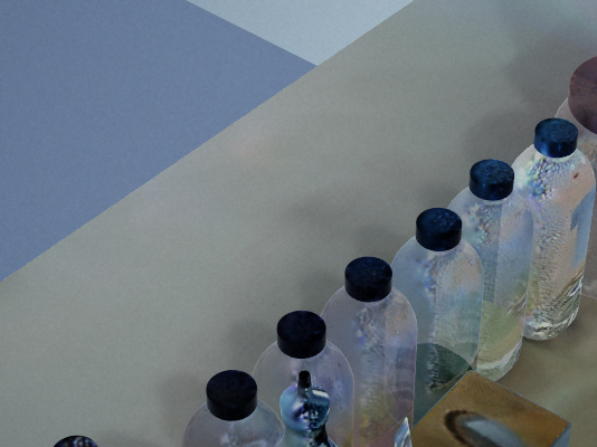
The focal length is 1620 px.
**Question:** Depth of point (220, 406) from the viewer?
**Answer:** about 1.21 m

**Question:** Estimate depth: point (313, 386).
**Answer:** about 1.16 m

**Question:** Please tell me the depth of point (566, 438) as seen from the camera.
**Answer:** about 1.39 m

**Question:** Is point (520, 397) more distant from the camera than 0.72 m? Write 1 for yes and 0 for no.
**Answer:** 1

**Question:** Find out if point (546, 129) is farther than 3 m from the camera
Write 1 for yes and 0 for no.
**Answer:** 0

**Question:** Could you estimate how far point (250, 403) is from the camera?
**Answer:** about 1.21 m

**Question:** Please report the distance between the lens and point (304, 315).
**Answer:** about 1.28 m

